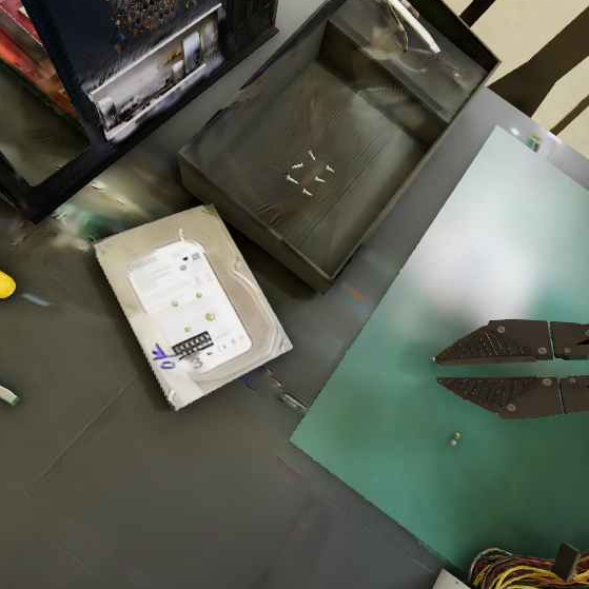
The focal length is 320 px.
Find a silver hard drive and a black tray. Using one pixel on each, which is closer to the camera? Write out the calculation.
Silver hard drive: at (198, 239), depth ≈ 25.8 cm
Black tray: at (338, 94), depth ≈ 34.3 cm
Comparison: 25.8 < 34.3
Answer: silver hard drive
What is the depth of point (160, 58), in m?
0.27
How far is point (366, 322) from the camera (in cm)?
29.3
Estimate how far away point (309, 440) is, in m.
0.26
